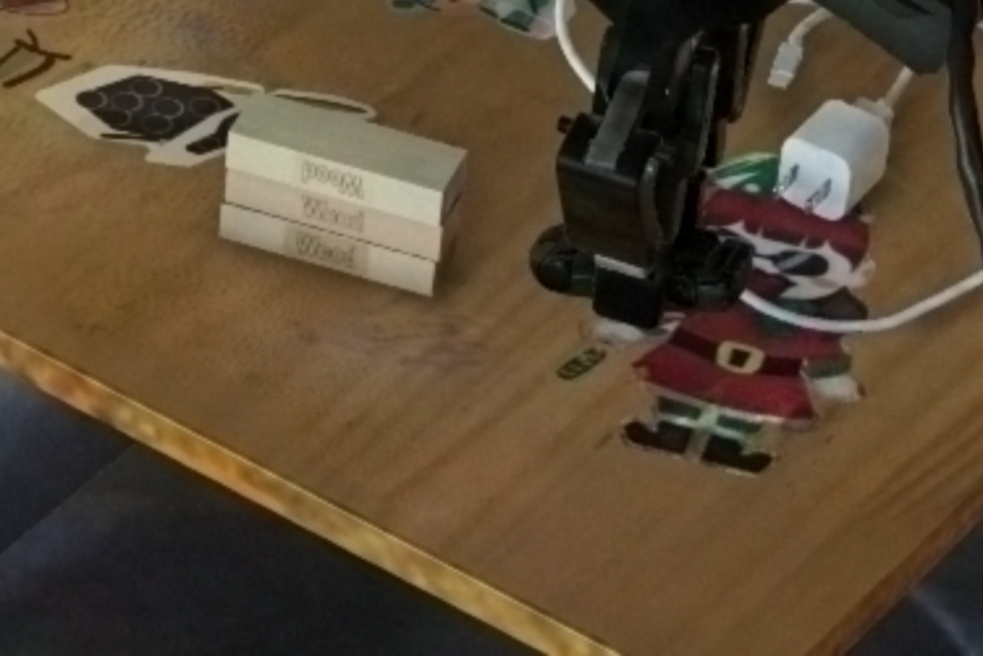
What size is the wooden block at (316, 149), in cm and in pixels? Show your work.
Actual size ≈ 7.8 cm
Opposite edges: (231, 125), (460, 190)
Apparent size = √((460 - 231)² + (190 - 125)²) = 238 px
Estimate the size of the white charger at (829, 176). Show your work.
Actual size ≈ 4.0 cm
Opposite edges: (820, 217), (846, 102)
Apparent size = √((846 - 820)² + (217 - 102)²) = 118 px
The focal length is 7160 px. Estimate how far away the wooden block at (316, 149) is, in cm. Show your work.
Distance from the camera = focal length · actual size / apparent size = 7160 · 7.8 / 238 = 234.7 cm
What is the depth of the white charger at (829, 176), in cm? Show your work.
Distance from the camera = focal length · actual size / apparent size = 7160 · 4.0 / 118 = 242.7 cm
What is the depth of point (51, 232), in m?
2.357
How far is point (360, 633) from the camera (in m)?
3.013
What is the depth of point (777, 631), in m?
2.226
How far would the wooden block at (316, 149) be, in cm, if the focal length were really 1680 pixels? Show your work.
Distance from the camera = focal length · actual size / apparent size = 1680 · 7.8 / 238 = 55.1 cm
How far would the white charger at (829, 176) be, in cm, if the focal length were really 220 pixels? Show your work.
Distance from the camera = focal length · actual size / apparent size = 220 · 4.0 / 118 = 7.5 cm
